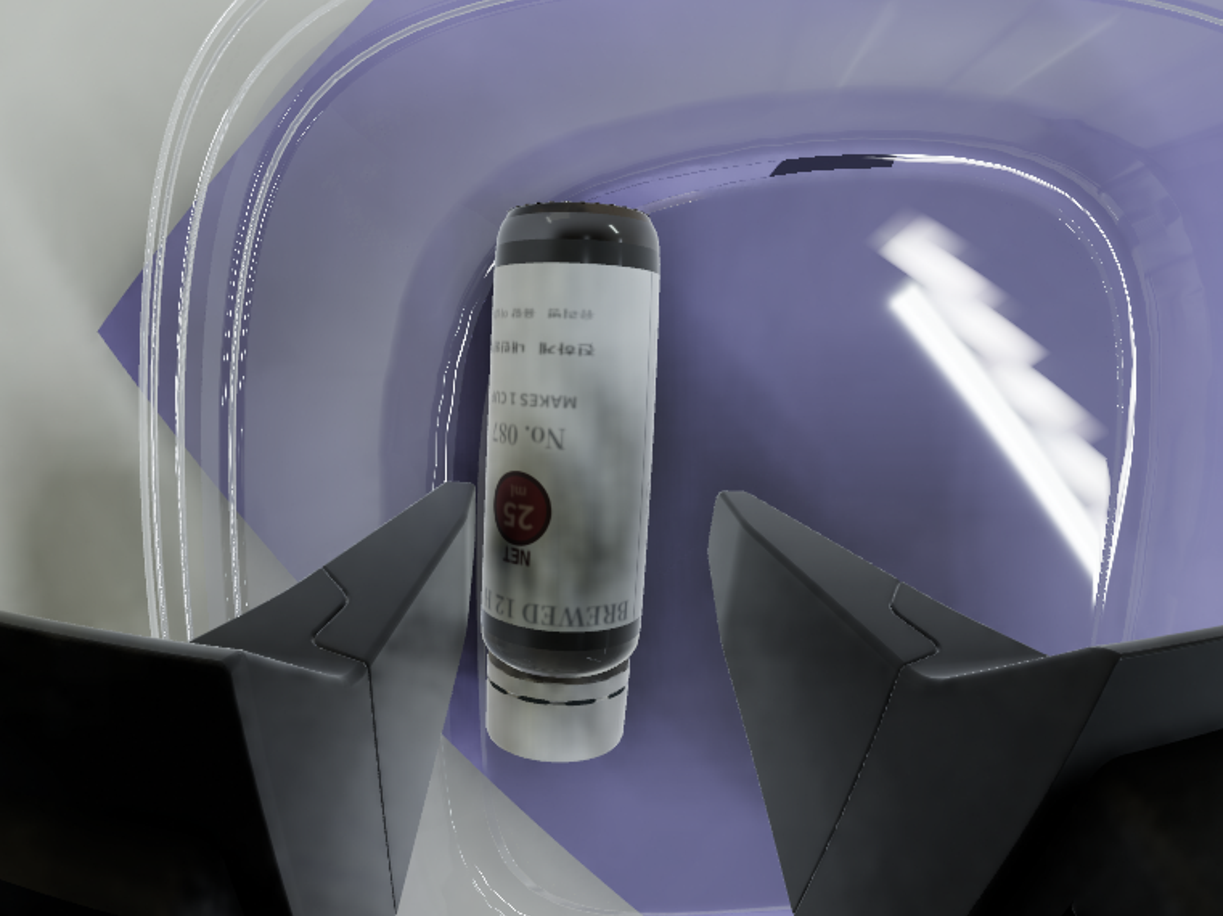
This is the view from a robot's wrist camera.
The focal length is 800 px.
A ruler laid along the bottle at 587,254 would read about 6.5 cm.
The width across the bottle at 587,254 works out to 2.3 cm.
